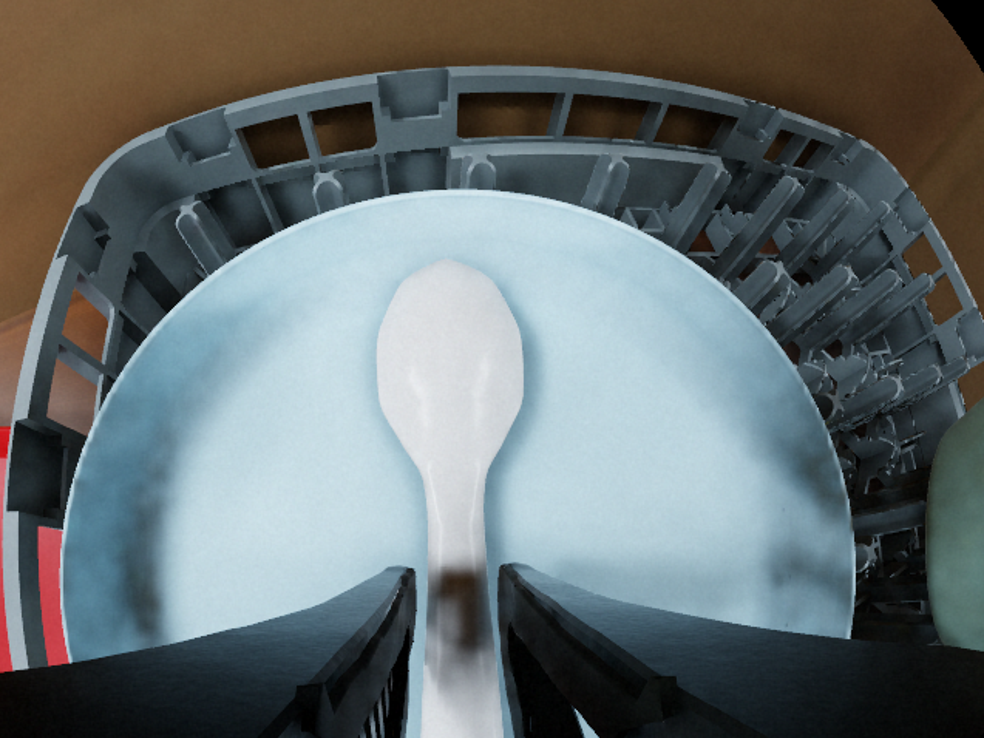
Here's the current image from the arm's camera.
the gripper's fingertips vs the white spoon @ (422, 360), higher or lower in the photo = lower
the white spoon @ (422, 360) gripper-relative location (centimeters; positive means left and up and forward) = (1, 4, 2)
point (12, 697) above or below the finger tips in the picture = below
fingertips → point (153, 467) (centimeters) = 8
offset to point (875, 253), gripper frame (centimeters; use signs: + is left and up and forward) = (-33, 13, 15)
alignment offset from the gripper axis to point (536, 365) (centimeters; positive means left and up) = (-2, 4)
